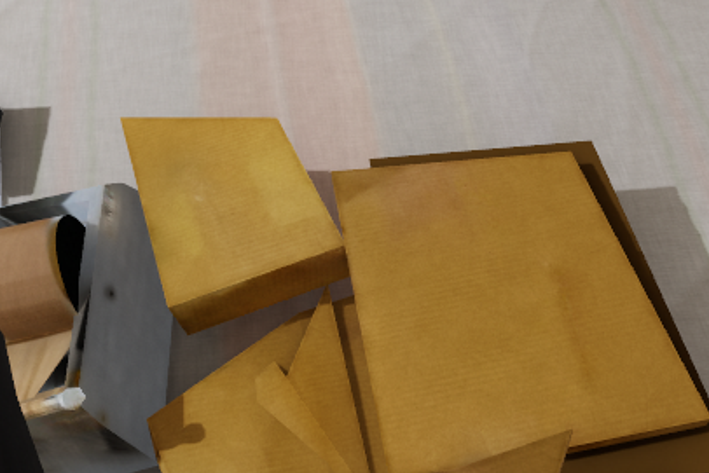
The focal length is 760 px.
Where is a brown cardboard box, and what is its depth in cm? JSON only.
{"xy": [238, 255], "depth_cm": 50.8}
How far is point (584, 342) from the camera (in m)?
0.475
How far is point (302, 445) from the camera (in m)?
0.491
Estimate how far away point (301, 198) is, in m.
0.530
